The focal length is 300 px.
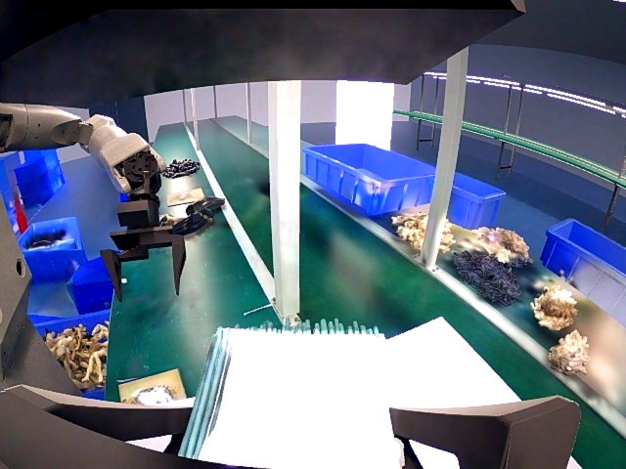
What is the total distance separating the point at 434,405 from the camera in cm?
14.4

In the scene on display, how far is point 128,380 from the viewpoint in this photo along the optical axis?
46.1 centimetres

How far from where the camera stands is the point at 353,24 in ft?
0.050

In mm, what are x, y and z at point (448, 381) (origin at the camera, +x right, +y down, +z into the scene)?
(83, 91, 158)

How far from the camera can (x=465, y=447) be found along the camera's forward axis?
0.046m

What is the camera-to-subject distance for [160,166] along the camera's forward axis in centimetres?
48.2

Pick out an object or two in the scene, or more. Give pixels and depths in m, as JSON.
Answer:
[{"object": "cream doll legs", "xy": [96, 359], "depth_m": 0.775}, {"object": "flat square board", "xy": [172, 200], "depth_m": 1.252}]

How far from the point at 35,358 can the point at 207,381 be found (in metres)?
0.575

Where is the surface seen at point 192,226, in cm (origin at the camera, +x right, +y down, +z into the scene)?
(-40.9, -2.8, 96.6)

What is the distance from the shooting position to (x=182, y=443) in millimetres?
85

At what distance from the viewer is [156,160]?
18.29 inches

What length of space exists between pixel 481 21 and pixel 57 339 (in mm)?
1336

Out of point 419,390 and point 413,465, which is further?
point 419,390

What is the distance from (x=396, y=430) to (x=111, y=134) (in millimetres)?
719

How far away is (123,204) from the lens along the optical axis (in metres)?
0.350

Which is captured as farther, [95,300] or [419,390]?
[95,300]

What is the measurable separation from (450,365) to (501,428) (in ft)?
0.500

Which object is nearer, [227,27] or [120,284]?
[227,27]
